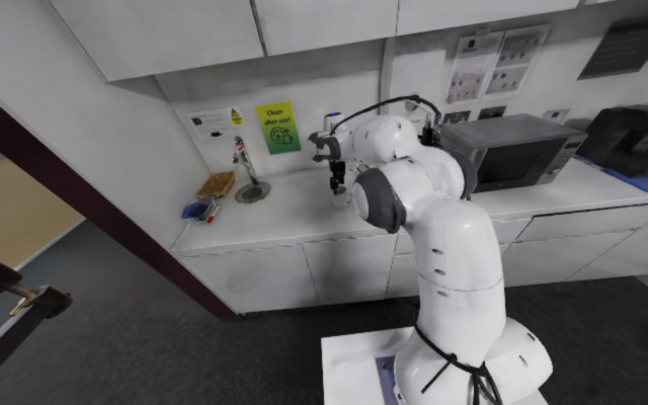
1. Estimate the distance between the camera and the base cabinet door seen at (x=618, y=259). I need it in centimeters.
113.0 centimeters.
2. Give me the range from the camera to the mat seen at (x=636, y=181). I need it in centimeters.
86.5 centimeters.
3. Pixel (x=434, y=16) vs pixel (x=437, y=176): is the first one nearer the camera? (yes/no)
No.
4. Say the depth of pixel (x=168, y=286). I need it in centimeters.
177.7 centimeters.
5. Camera distance of pixel (x=424, y=358)? I need it in centimeters.
30.0 centimeters.
6. i need the depth for pixel (x=256, y=268)
I need it in centimeters.
101.5 centimeters.
7. How far is pixel (x=158, y=360) from me, looking through this camera? I need it in centimeters.
133.7 centimeters.
